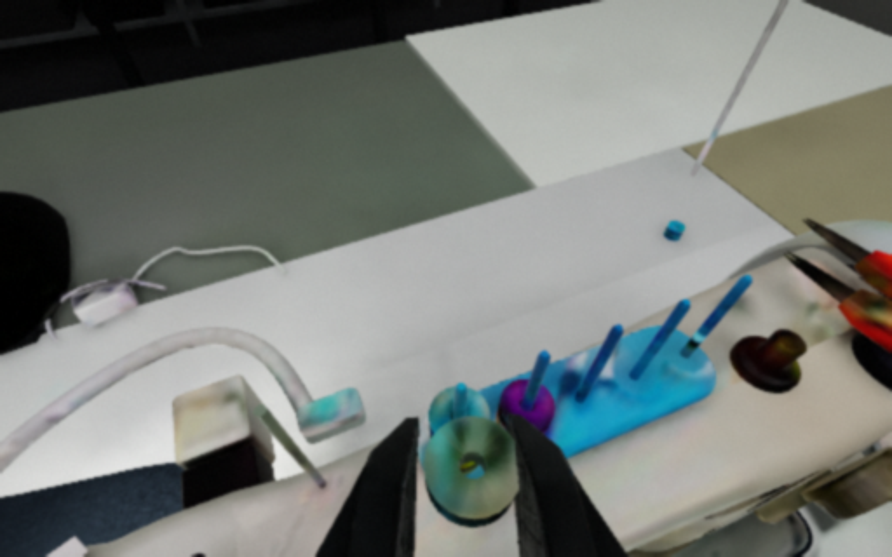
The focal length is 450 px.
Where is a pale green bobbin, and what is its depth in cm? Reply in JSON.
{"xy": [499, 477], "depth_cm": 9.1}
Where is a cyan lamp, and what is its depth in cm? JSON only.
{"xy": [338, 404], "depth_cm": 20.8}
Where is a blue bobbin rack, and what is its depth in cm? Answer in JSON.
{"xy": [586, 415], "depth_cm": 18.2}
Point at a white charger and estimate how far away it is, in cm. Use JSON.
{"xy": [84, 303], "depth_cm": 46.6}
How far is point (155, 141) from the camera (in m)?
0.709
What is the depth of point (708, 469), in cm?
17.2
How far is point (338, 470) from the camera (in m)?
0.176
